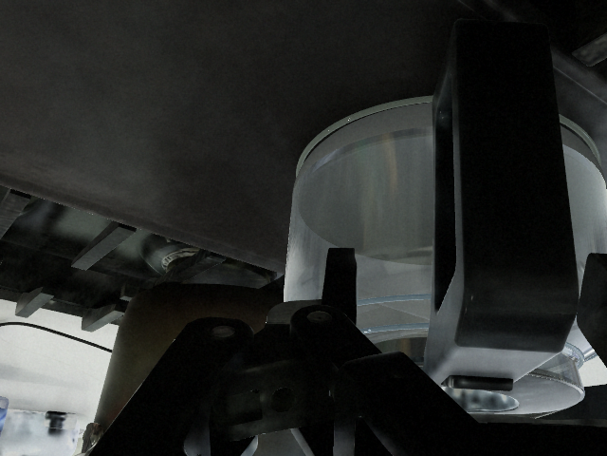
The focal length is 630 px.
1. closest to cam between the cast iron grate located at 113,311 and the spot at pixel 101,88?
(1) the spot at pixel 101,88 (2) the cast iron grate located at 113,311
1
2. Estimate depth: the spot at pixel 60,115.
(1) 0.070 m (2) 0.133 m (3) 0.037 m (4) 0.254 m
4
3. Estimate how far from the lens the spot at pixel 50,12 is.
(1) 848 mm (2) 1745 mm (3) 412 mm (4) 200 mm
4
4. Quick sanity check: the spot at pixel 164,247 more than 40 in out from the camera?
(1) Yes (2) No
2
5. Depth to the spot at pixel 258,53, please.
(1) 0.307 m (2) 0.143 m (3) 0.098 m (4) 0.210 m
4
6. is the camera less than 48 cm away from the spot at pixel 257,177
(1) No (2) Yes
2
